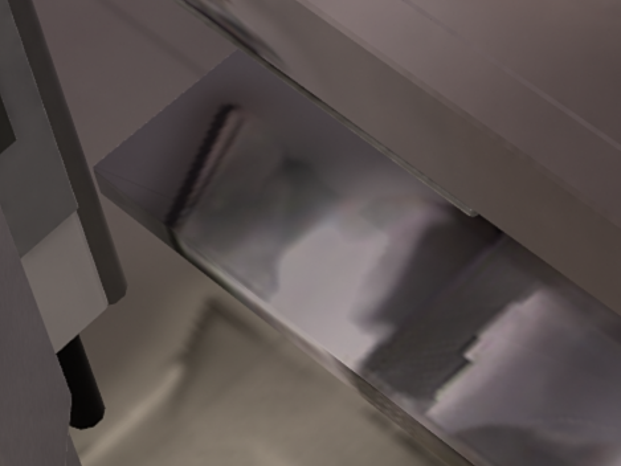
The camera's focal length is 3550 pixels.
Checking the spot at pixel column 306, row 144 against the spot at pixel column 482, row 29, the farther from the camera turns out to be the spot at pixel column 306, row 144.
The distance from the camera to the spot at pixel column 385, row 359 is 284 cm.
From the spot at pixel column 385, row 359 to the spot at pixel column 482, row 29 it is 72 cm.
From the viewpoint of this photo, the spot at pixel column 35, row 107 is 267 cm away.
